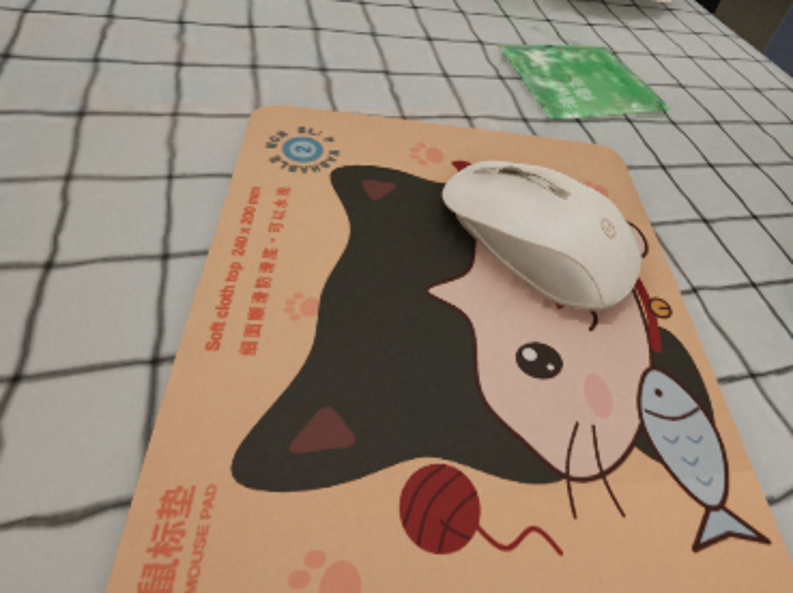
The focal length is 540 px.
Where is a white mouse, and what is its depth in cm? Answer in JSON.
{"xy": [549, 241], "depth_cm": 22.0}
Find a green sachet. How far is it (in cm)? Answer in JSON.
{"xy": [607, 80], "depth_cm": 38.1}
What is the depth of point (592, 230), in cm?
22.2
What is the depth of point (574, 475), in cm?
18.2
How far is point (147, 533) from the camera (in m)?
0.15
